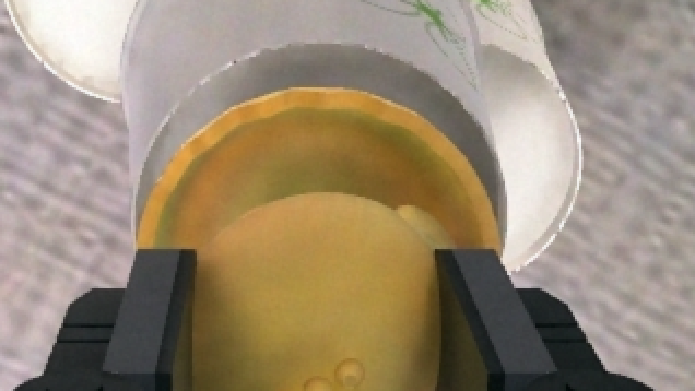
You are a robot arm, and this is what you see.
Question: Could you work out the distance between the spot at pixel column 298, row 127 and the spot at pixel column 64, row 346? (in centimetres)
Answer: approx. 5.4 cm

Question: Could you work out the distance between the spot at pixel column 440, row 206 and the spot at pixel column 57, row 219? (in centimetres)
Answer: approx. 19.8 cm

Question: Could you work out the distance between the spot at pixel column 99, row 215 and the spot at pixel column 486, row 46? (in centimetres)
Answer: approx. 13.2 cm

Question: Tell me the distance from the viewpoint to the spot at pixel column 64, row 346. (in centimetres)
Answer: approx. 14.5 cm

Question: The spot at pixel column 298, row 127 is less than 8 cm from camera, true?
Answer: no

